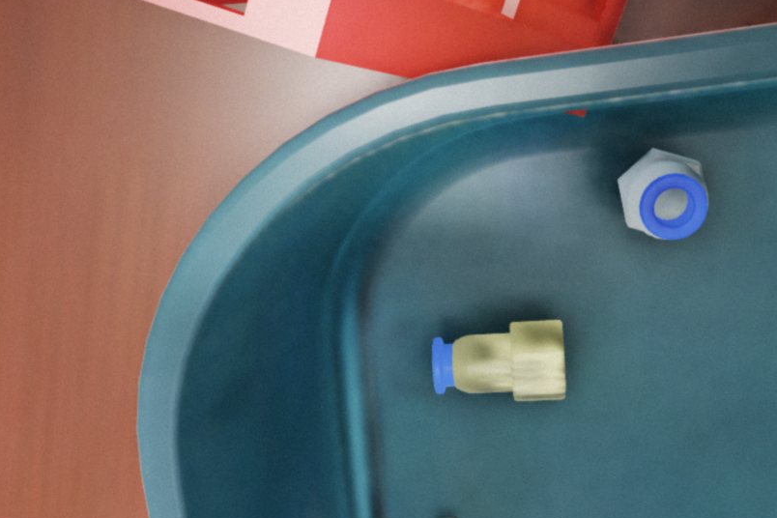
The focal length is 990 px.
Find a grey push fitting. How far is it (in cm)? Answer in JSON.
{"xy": [672, 181], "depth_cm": 15.5}
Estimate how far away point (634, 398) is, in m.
0.191
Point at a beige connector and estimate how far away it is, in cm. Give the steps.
Pixel: (503, 355)
Endpoints: (432, 364), (564, 359)
Span in pixels = √((564 − 432)² + (364 − 359)²) = 132 px
True span ≈ 2.4 cm
Distance = focal length × true span ÷ span in pixels = 990 × 2.4 ÷ 132 = 18.0 cm
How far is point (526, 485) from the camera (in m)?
0.199
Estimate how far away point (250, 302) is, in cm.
14.4
